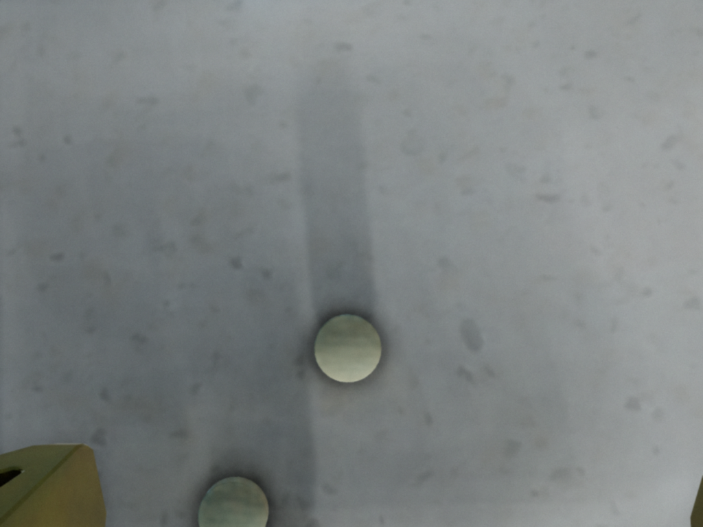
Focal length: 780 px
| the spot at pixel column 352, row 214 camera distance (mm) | 133 |
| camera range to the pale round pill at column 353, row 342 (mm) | 126 |
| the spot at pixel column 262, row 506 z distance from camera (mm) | 124 |
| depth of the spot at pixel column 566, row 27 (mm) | 135 |
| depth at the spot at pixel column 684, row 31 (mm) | 135 |
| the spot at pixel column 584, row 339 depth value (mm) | 132 |
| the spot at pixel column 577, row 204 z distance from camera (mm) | 134 |
